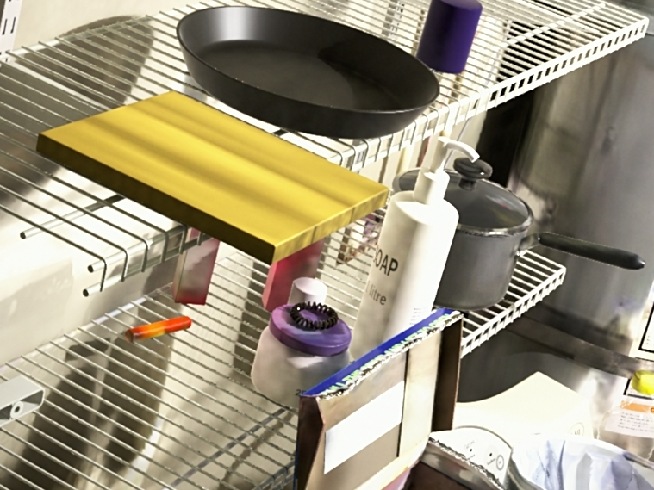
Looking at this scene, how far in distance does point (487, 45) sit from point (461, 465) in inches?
37.36

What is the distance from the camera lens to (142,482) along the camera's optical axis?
222.4 cm

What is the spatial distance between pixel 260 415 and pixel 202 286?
1.729 feet

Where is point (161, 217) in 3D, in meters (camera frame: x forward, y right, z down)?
(1.971, -0.194, -0.032)

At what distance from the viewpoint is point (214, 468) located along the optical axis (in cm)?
241.5

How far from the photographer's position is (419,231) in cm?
188.3

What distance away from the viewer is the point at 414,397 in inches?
72.95

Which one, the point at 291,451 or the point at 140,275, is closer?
the point at 140,275

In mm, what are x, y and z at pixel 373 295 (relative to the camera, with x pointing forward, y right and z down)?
(1934, 53, 58)

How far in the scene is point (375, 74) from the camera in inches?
67.72

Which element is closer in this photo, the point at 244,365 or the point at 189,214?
the point at 189,214

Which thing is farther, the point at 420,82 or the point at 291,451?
the point at 291,451

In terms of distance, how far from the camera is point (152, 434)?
2.191m

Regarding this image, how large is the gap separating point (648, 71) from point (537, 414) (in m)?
0.541

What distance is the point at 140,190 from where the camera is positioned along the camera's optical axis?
1313 millimetres

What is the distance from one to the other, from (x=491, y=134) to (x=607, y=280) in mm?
363

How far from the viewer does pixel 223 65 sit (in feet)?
5.411
